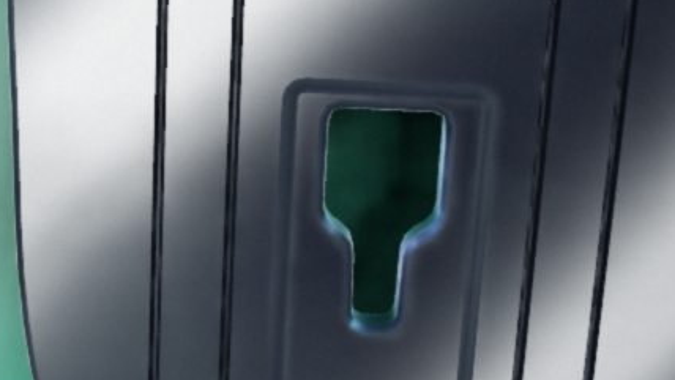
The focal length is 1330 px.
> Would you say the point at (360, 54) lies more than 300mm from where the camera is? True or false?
false
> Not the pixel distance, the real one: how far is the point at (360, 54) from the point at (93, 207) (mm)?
approx. 35mm
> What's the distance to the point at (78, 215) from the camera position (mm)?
approx. 152mm
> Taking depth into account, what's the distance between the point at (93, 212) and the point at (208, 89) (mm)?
approx. 20mm
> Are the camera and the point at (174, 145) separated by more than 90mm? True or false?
true
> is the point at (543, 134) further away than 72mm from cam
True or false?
true
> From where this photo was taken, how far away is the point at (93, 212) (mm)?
approx. 152mm
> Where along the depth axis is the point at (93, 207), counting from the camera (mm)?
approx. 152mm
